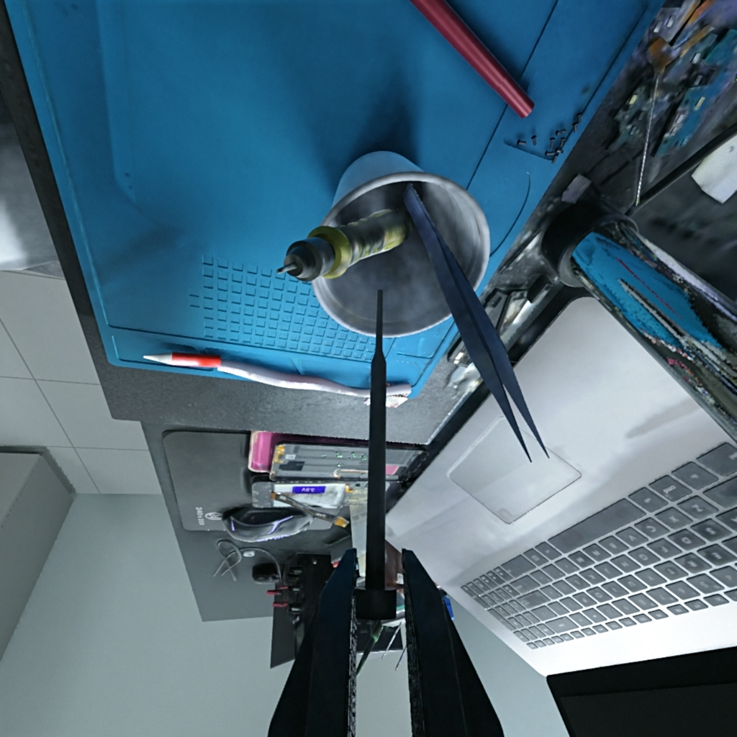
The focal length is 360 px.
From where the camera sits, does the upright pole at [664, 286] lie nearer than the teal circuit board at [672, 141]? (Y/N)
Y.
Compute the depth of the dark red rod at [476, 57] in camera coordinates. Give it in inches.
Around 5.6 inches.
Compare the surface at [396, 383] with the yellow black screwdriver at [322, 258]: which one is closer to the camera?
The yellow black screwdriver at [322, 258], it seems.
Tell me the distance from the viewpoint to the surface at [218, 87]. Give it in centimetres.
Roughly 14.7 centimetres from the viewpoint.
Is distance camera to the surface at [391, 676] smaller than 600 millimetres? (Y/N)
N.
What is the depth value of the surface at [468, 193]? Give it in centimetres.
About 12.0 centimetres.
